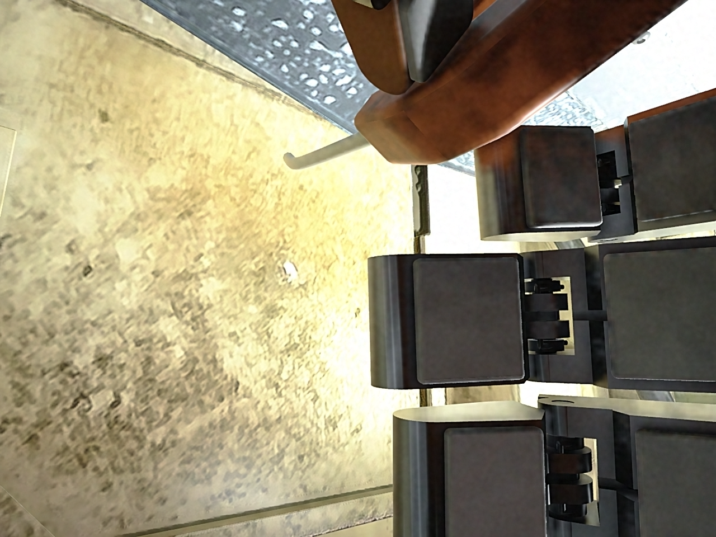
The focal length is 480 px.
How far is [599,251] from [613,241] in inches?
2.04

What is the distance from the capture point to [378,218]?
730mm

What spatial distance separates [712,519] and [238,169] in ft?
1.825

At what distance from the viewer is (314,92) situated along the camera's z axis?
46.9cm

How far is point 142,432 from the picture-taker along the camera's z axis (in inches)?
17.88

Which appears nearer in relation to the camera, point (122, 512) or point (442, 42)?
point (442, 42)

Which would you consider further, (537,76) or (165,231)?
(165,231)

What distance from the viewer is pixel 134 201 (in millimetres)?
488

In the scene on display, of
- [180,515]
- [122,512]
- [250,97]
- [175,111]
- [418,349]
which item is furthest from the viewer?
[250,97]

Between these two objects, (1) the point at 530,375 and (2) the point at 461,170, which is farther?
(2) the point at 461,170

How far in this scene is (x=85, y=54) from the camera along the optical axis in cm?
48.3

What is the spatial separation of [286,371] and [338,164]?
0.302 meters

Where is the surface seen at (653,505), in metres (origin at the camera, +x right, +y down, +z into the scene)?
(0.056, 0.045, 0.093)

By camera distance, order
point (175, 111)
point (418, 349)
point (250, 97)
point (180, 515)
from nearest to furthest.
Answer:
1. point (418, 349)
2. point (180, 515)
3. point (175, 111)
4. point (250, 97)

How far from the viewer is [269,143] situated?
617 mm

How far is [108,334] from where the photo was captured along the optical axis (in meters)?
0.450

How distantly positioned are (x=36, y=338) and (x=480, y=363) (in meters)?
0.432

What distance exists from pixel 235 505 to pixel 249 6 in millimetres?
469

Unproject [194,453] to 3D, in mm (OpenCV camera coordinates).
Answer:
(-163, 184, 483)

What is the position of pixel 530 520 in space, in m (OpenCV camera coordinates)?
(0.033, 0.049, 0.094)

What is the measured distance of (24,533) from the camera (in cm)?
36.6

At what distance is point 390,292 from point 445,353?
17 mm

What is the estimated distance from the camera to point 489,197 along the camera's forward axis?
0.420 ft
